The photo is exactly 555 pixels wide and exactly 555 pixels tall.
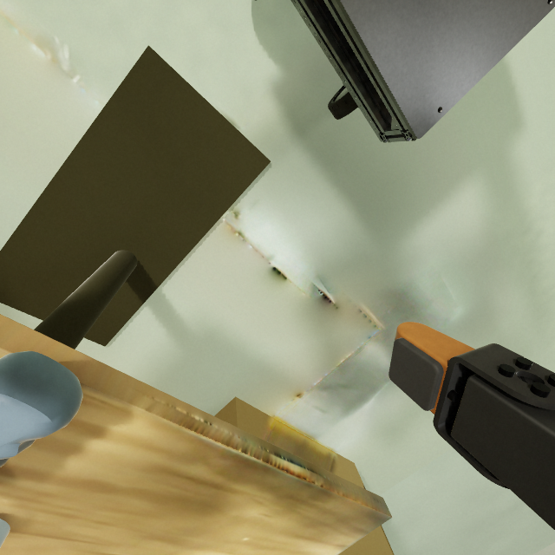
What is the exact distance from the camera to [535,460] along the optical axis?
0.071 meters

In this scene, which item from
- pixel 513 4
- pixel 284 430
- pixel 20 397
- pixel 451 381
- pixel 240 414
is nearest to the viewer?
pixel 451 381

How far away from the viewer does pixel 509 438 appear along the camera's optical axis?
0.252 feet

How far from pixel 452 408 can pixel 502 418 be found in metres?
0.025

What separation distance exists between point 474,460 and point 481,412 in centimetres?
2.1

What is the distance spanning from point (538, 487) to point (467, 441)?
0.019m

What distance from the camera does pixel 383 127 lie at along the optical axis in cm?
58.7

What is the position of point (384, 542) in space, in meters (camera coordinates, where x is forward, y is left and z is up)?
(1.313, -0.532, -1.317)

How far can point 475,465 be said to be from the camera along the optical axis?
0.291 feet

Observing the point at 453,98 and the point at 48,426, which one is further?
the point at 453,98

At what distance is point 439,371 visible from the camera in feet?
0.309

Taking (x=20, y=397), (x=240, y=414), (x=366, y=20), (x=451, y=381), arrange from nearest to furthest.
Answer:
(x=451, y=381) < (x=20, y=397) < (x=366, y=20) < (x=240, y=414)

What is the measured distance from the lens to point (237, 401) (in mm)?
1232

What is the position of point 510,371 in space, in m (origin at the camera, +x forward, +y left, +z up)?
(0.079, -0.069, -0.028)

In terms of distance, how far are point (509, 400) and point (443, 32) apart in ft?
2.059

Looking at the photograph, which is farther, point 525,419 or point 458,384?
point 458,384

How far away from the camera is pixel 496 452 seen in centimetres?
8.1

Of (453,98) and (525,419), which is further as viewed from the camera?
(453,98)

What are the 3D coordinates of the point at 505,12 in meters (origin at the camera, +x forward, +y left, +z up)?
(0.457, -0.394, 0.458)

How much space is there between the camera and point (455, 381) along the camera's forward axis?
95 mm

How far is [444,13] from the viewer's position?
0.440 meters

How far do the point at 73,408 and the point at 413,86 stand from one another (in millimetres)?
644

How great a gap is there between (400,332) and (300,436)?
156.1 centimetres
